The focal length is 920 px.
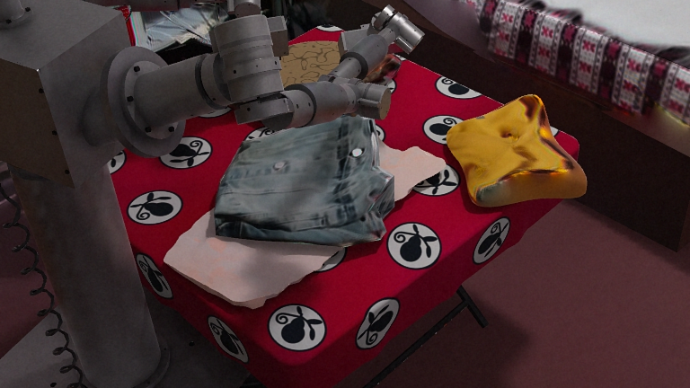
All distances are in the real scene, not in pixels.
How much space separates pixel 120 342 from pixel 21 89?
24.46 inches

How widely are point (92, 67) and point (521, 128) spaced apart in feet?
3.140

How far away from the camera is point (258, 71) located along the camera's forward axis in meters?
1.236

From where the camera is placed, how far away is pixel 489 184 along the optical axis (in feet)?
6.014

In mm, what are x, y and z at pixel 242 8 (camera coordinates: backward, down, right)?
(-1851, -372, -206)

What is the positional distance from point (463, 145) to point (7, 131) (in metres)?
0.931

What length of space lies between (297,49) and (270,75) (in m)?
1.053

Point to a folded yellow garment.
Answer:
[505, 159]

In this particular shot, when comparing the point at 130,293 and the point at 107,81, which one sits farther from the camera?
the point at 130,293

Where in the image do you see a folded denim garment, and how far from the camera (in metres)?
(288, 189), 1.821 metres

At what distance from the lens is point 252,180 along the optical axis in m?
1.850

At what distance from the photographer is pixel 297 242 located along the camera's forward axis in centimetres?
174.9

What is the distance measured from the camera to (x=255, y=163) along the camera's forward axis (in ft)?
6.171

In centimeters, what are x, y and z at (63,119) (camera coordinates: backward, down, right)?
(-134.3, -10.9, -40.9)

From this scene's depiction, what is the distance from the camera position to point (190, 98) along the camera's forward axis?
4.217ft

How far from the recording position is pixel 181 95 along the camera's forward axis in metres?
1.289

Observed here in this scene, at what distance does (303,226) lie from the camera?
1753mm

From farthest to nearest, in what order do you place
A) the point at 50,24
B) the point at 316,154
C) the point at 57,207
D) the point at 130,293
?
1. the point at 316,154
2. the point at 130,293
3. the point at 57,207
4. the point at 50,24

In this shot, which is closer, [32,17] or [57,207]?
[32,17]
